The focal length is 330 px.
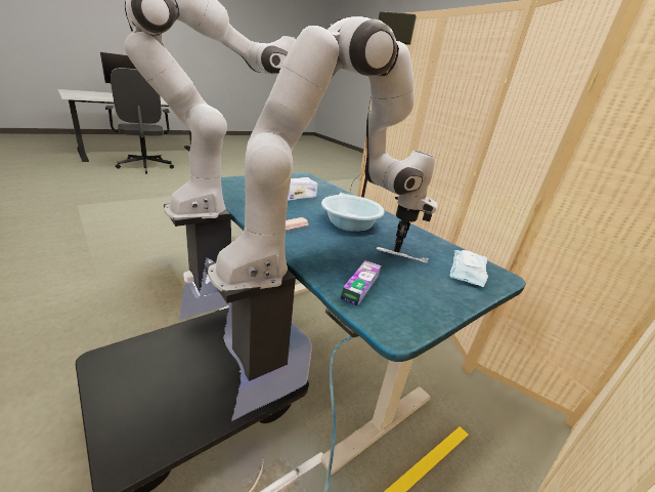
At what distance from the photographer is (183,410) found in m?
1.16

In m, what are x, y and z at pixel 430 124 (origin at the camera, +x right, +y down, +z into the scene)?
(0.629, -0.742, 2.019)

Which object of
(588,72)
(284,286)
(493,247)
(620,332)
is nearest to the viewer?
(284,286)

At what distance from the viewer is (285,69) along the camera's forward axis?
0.72m

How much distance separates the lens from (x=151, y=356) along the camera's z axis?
4.429ft

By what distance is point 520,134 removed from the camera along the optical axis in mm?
1460

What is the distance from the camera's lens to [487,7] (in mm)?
1616

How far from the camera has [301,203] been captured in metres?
1.55

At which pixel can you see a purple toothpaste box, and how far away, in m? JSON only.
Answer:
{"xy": [359, 284], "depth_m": 0.917}

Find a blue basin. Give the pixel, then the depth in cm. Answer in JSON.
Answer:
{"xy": [366, 218], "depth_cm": 127.2}

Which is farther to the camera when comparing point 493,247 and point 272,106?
point 493,247

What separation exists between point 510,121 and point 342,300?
4.112 ft

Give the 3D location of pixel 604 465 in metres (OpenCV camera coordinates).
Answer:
(0.608, 0.482, 0.725)

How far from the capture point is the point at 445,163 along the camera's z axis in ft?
6.42

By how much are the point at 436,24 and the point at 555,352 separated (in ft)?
5.99

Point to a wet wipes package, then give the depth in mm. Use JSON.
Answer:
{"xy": [467, 267], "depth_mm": 1087}

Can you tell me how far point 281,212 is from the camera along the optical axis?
859 millimetres

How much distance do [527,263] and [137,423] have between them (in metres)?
1.61

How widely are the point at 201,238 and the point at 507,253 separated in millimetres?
1322

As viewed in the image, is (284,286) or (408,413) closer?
(284,286)
